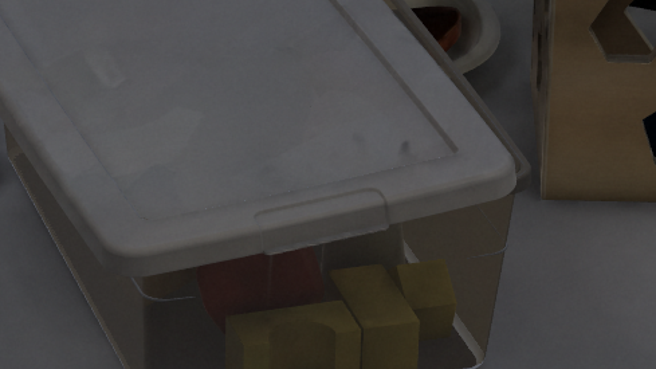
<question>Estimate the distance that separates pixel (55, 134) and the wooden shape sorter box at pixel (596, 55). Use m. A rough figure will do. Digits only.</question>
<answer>0.3</answer>
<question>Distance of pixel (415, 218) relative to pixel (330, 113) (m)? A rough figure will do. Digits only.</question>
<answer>0.1</answer>
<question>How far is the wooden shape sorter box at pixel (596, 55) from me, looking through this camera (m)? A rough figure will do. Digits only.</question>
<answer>2.1</answer>
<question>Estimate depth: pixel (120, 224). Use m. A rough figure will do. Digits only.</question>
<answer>1.9</answer>
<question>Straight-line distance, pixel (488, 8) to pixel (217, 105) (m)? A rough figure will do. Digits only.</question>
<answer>0.4</answer>
